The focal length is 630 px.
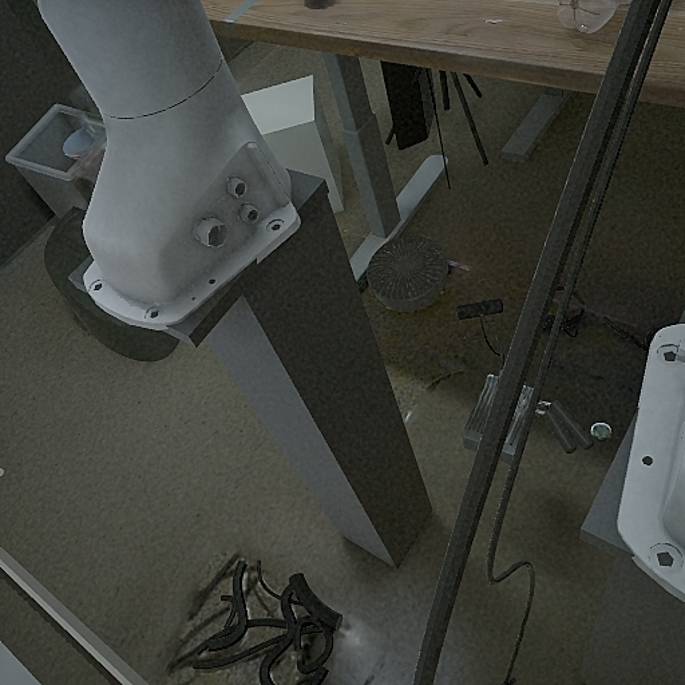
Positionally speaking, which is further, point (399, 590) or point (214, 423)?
point (214, 423)

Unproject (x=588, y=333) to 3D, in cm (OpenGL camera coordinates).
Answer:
(56.6, 2.0, -146.5)

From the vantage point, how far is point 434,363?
1518mm

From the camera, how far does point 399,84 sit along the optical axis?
6.050 ft

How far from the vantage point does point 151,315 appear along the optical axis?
0.551 m

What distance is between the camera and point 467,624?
116.8 cm

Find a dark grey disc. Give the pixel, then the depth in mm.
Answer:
(394,285), 1586 mm

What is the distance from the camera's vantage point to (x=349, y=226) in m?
1.866

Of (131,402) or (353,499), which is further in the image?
(131,402)

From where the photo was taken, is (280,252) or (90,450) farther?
(90,450)

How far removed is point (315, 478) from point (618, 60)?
0.890 m

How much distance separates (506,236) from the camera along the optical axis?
5.574 ft

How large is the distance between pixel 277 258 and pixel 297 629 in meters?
0.869

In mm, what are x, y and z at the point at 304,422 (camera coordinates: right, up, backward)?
(-49, -101, -808)

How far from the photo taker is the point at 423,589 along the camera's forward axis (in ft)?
4.011

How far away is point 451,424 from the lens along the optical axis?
1.412m

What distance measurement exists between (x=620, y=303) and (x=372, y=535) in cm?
82.4

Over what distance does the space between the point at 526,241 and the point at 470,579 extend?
0.887m
